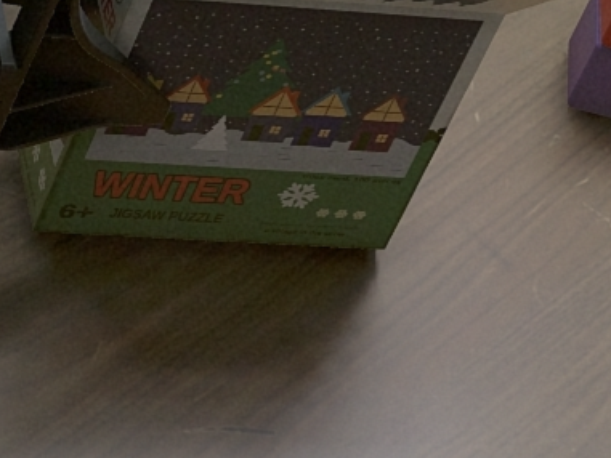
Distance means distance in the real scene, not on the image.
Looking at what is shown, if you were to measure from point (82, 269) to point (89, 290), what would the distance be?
1.1cm

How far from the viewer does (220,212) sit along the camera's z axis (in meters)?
1.914

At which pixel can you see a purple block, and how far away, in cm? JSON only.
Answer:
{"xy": [595, 90], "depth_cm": 204.0}

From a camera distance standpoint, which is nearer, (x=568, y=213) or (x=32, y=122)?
(x=32, y=122)

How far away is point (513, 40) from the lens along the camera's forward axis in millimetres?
2069

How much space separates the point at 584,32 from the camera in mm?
2049

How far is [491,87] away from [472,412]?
185 millimetres

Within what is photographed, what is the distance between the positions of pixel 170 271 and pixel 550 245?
0.572 ft

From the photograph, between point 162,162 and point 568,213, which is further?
point 568,213

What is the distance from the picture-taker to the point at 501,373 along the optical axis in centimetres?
193.9

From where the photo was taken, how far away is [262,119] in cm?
187.2

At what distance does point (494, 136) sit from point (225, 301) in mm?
170

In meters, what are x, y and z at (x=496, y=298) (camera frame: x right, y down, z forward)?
(0.079, 0.029, 1.966)

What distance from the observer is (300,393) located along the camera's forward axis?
1900 mm

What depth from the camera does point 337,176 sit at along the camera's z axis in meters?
1.911

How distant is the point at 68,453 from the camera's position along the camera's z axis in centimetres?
184.5

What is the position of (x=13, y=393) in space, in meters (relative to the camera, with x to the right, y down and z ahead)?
(-0.114, 0.064, 1.856)

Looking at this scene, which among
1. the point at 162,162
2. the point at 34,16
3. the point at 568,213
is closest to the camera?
the point at 34,16
